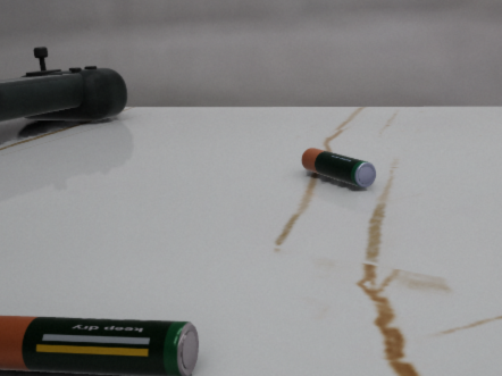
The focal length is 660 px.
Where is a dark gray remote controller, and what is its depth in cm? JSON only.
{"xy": [28, 101], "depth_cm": 42.8}
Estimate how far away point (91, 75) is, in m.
0.482
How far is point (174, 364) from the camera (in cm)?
12.0
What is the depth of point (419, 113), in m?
0.470
